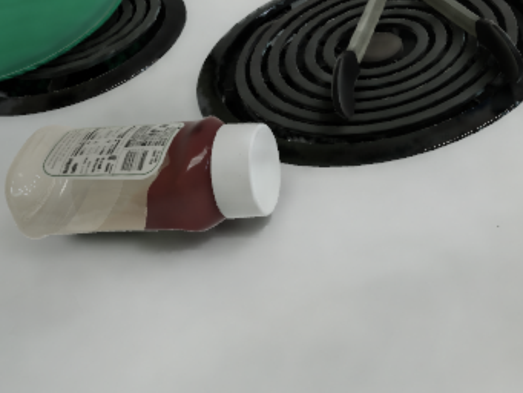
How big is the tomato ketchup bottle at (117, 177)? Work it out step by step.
Physical size ≈ 12.0 cm
Opposite edges: (4, 183), (211, 173)
Size in the image = √((211 - 4)² + (183 - 173)²) = 207 px
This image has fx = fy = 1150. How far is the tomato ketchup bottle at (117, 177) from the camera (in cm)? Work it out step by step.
Depth = focal length · physical size / size in the image = 1150 · 12.0 / 207 = 66.7 cm
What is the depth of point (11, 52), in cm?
84.3
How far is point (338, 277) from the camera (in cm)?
60.2
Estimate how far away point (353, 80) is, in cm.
72.2
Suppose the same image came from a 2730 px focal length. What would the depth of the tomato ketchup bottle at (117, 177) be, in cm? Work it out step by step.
Depth = focal length · physical size / size in the image = 2730 · 12.0 / 207 = 158.3 cm
